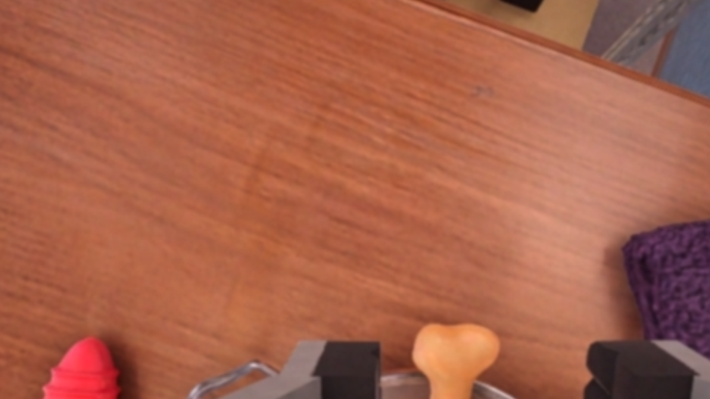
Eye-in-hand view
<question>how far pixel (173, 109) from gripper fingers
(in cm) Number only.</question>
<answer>13.8</answer>
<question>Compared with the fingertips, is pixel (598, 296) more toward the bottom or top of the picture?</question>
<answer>top</answer>
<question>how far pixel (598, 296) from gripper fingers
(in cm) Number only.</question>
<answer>8.7</answer>
